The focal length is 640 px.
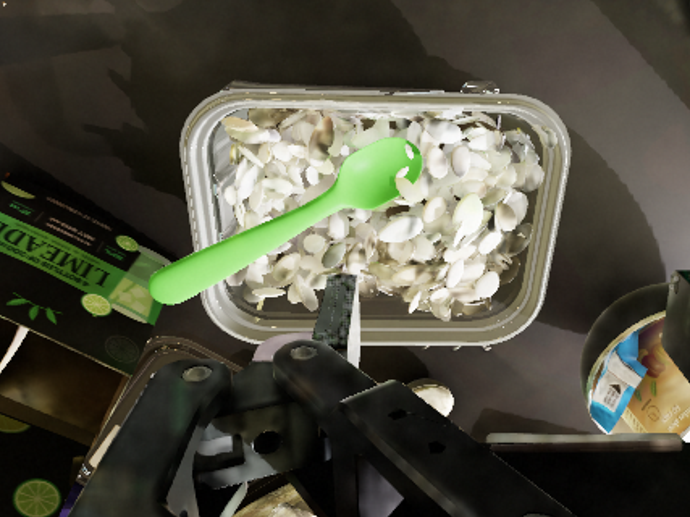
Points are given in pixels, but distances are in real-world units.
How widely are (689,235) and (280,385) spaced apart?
0.371 metres

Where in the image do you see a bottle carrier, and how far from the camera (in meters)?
(68, 314), 0.322 meters

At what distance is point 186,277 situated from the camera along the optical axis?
12.96 inches

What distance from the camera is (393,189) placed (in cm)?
33.9

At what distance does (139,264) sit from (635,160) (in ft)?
0.985

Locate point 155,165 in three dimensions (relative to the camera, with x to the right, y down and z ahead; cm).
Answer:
(-11.0, -5.4, 38.1)

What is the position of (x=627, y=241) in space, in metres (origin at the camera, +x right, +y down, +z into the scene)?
(0.181, -0.011, 0.405)

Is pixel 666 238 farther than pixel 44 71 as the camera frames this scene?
Yes

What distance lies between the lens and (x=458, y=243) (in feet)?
1.135

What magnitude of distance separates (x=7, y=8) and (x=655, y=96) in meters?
0.350

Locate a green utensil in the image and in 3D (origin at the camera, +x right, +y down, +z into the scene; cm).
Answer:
(369, 173), at (1.3, -4.4, 33.6)

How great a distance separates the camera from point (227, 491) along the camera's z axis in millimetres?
117

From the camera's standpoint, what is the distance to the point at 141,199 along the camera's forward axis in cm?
39.3

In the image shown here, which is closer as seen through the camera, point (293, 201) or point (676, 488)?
point (676, 488)

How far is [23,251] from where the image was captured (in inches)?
13.29

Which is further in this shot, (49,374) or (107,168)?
(107,168)

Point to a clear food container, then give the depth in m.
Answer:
[210, 223], 0.331 m

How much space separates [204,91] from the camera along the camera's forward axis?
0.359 m

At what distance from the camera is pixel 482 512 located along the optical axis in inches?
2.87

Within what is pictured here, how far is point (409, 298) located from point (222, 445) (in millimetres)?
260
